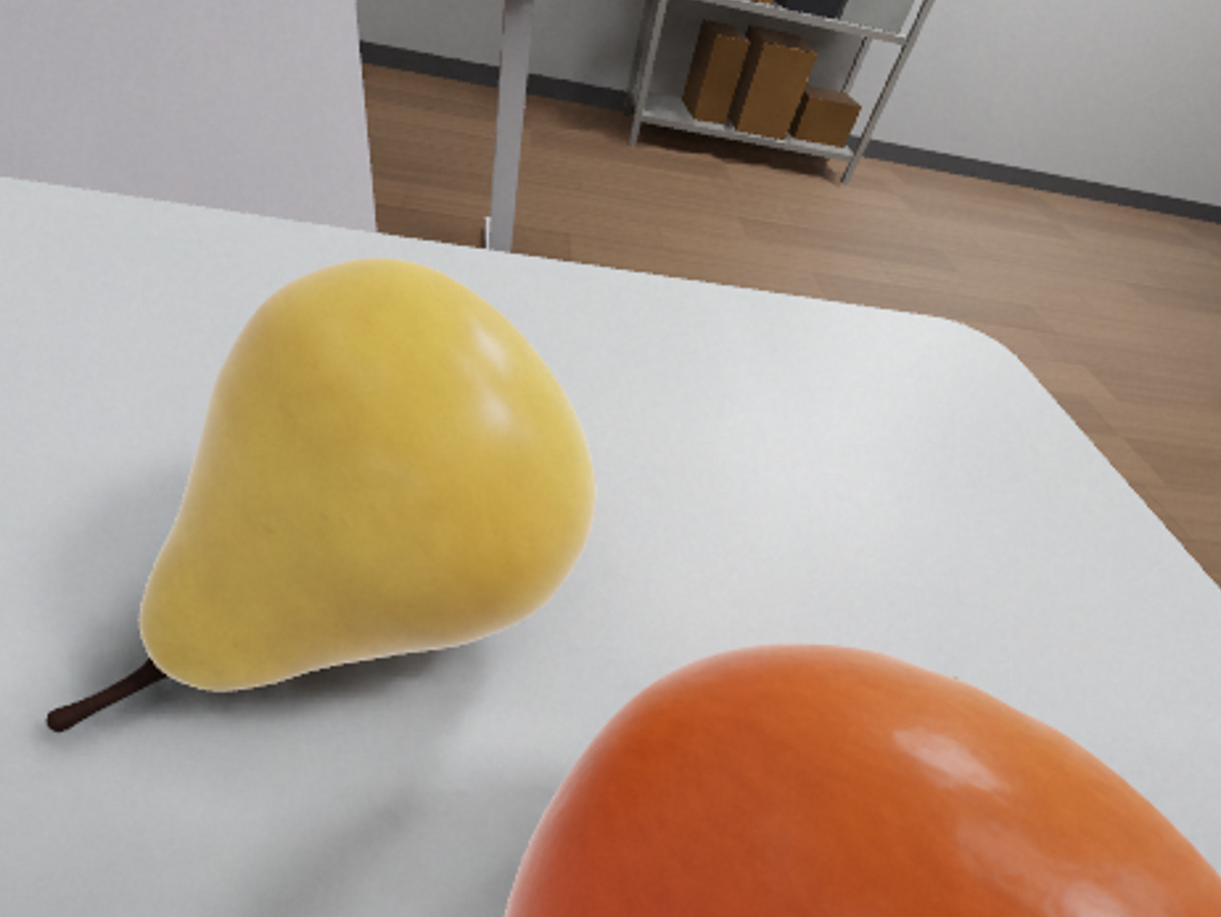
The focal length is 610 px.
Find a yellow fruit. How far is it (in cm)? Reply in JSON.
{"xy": [363, 545], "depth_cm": 8.7}
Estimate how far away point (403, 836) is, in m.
0.11
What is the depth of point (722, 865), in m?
0.05
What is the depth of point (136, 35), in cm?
36.7
